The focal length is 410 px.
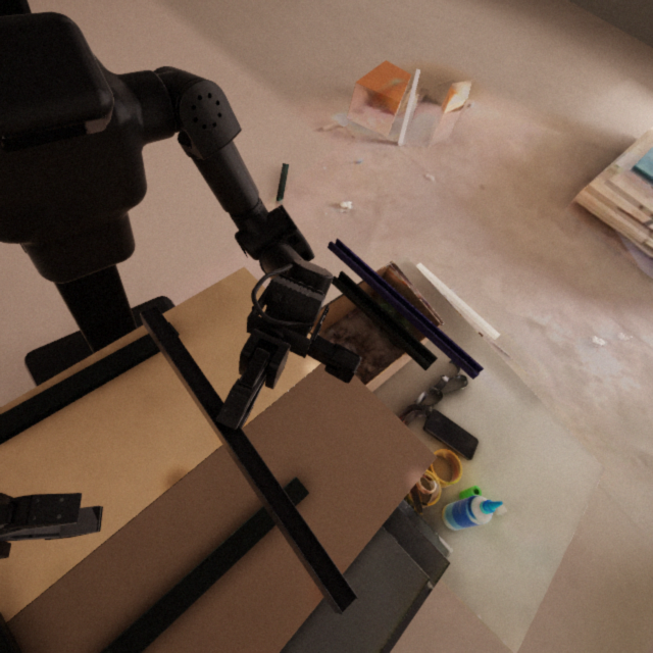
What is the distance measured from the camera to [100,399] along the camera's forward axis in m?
0.770

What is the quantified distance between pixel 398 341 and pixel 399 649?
1199 mm

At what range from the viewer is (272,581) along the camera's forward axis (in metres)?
0.678

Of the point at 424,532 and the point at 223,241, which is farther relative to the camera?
the point at 223,241

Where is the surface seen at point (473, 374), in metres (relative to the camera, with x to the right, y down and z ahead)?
(0.361, 0.119, 1.012)

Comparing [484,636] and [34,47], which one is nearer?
[34,47]

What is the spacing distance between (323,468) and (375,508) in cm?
12.0

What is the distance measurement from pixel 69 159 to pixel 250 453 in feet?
1.576

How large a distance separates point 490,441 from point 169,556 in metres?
0.866

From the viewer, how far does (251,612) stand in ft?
2.132

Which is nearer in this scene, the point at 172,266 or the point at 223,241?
the point at 172,266

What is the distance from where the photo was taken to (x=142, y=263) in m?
2.084

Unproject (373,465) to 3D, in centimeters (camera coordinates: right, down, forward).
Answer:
(9.3, 27.4, 81.2)

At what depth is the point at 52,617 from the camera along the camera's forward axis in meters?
0.598

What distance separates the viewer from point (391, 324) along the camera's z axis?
1.055m

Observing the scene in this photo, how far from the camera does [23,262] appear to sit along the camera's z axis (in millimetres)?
1951

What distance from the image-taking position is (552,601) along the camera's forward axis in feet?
5.430

